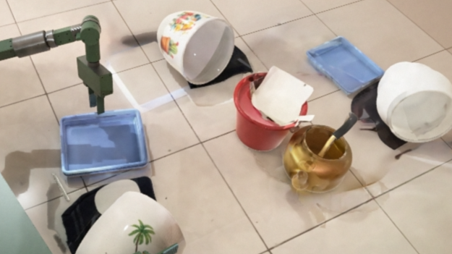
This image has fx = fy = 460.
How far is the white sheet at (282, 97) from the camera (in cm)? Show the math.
Real span ≈ 15.1 cm
Edges: (260, 84), (300, 109)
Span in the image = √((300 - 260)² + (109 - 84)²) = 47 px
Distance = focal length · real span / span in the image = 460 · 15.1 / 47 = 147.8 cm
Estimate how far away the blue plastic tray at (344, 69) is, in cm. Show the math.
Real span ≈ 25.0 cm
Edges: (322, 43), (367, 84)
Span in the image = √((367 - 322)² + (84 - 43)²) = 61 px
Distance = focal length · real span / span in the image = 460 · 25.0 / 61 = 188.5 cm
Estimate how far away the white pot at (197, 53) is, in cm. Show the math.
Real span ≈ 28.2 cm
Edges: (169, 15), (224, 67)
Span in the image = √((224 - 169)² + (67 - 15)²) = 76 px
Distance = focal length · real span / span in the image = 460 · 28.2 / 76 = 170.7 cm
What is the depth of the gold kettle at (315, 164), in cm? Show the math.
Real span ≈ 20.8 cm
Edges: (312, 191), (322, 125)
Span in the image = √((322 - 312)² + (191 - 125)²) = 67 px
Distance = focal length · real span / span in the image = 460 · 20.8 / 67 = 142.8 cm
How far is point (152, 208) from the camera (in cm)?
111.2
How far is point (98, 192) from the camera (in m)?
1.37
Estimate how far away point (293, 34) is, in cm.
193.7
